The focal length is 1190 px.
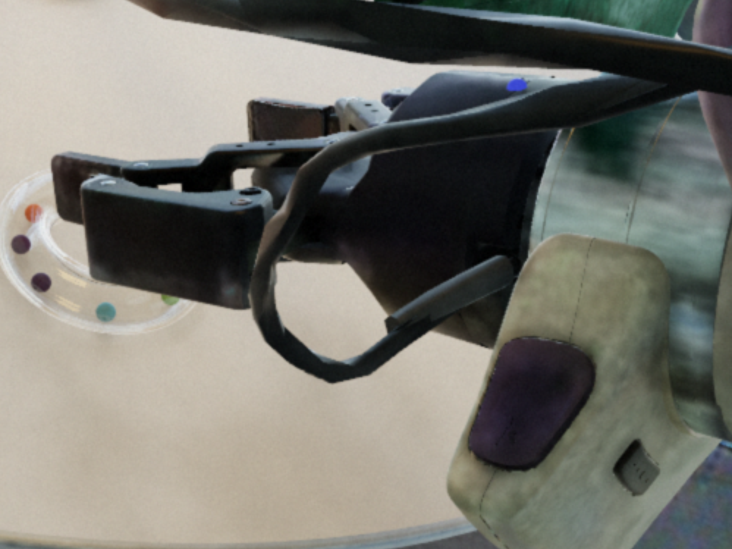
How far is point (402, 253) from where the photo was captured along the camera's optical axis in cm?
31.1

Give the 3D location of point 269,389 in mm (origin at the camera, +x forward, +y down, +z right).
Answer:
(446, 44, -37)

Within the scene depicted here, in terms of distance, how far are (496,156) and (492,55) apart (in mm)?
209

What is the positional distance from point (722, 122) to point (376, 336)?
1.021 ft

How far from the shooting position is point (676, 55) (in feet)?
0.276

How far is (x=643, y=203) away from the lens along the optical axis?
0.864 feet

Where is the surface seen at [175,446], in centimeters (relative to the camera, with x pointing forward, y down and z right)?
(40.6, 6.0, -6.6)

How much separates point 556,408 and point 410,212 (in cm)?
7.1

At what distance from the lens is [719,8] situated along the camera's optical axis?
0.184 m

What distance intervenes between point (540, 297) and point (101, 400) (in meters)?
0.193

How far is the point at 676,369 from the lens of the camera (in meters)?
0.267

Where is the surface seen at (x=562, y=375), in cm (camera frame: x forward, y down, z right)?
(26.5, 2.2, 4.3)

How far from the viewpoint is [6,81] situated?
52.4cm

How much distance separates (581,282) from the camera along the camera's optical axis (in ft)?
0.876

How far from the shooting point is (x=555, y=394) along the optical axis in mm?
265

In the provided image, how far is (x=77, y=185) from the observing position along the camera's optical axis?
37.0 cm

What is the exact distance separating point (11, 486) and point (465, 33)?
0.314 m
